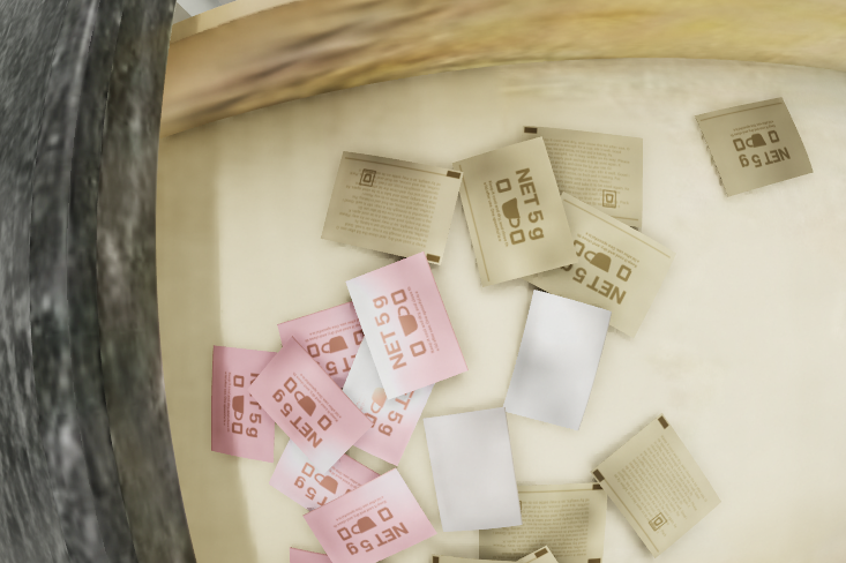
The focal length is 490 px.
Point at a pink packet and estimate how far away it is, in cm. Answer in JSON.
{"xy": [411, 320], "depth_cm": 22.2}
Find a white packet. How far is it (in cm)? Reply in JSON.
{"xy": [553, 352], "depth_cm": 22.0}
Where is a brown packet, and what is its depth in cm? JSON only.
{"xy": [390, 188], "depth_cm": 22.9}
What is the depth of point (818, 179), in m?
0.210
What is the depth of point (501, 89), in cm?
23.0
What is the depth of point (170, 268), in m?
0.248
